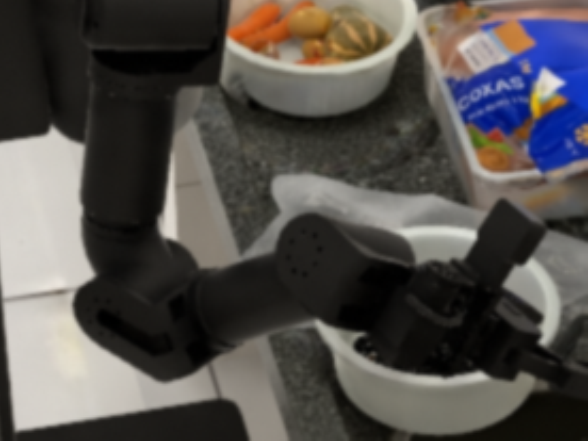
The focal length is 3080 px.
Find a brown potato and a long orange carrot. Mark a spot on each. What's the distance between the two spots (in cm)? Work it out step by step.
Brown potato: at (303, 18), depth ≈ 367.6 cm
Long orange carrot: at (265, 15), depth ≈ 371.6 cm
Offset across the image ≈ 4.3 cm
Depth offset = 371.6 - 367.6 = 4.0 cm
Distance = √(offset across the image² + depth offset²) = √(4.3² + 4.0²) = 5.9 cm
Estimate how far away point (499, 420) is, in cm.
322.3
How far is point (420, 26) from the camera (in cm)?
357.1
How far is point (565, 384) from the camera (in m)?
2.858
